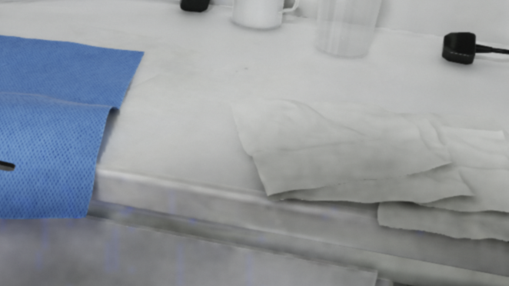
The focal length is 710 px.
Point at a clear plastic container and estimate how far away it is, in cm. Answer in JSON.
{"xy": [353, 30], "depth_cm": 99.8}
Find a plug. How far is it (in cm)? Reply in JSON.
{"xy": [457, 47], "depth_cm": 103.0}
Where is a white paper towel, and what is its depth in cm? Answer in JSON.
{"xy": [423, 189], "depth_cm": 68.0}
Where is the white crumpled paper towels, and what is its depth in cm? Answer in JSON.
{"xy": [363, 151], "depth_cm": 72.6}
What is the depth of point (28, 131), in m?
0.72
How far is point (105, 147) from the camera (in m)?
0.73
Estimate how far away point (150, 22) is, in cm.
109.1
